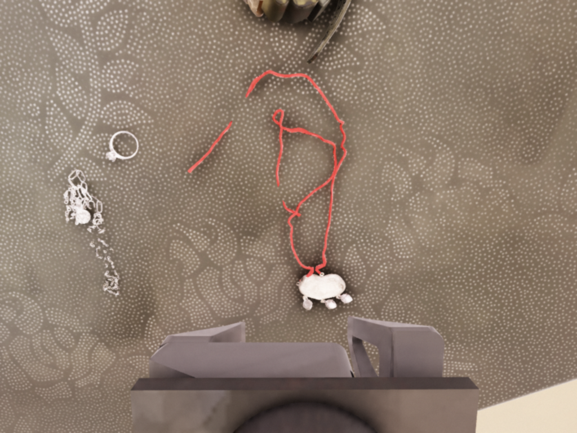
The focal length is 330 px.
- I need to know: is the pendant necklace at pixel x=314, y=286 over 7 inches from the camera?
(A) Yes
(B) No
- A
- How far does the ring at pixel x=112, y=154 lie from the point of view of this shot?
(A) 9 inches
(B) 35 inches
(C) 14 inches
(D) 22 inches
- A
- If I'm looking through this camera, how far away is pixel x=96, y=283?
(A) 10 inches
(B) 15 inches
- A
- If I'm looking through this camera, how far away is pixel x=305, y=286?
(A) 7 inches
(B) 10 inches
- B
- dist the ring at pixel x=112, y=154 to the pendant necklace at pixel x=314, y=286?
(A) 7 inches
(B) 60 inches
(C) 29 inches
(D) 14 inches
- A
- Would you say pixel x=576, y=268 is behind pixel x=191, y=381, depth-wise, from the camera's view?
(A) Yes
(B) No
- A
- Who is nearer to the camera, pixel x=309, y=366 or pixel x=232, y=203?
(A) pixel x=309, y=366
(B) pixel x=232, y=203
- A
- Estimate how far pixel x=576, y=268 lies from pixel x=191, y=381 in the physical scene.
(A) 5 inches
(B) 17 inches
(C) 12 inches
(D) 8 inches
- C
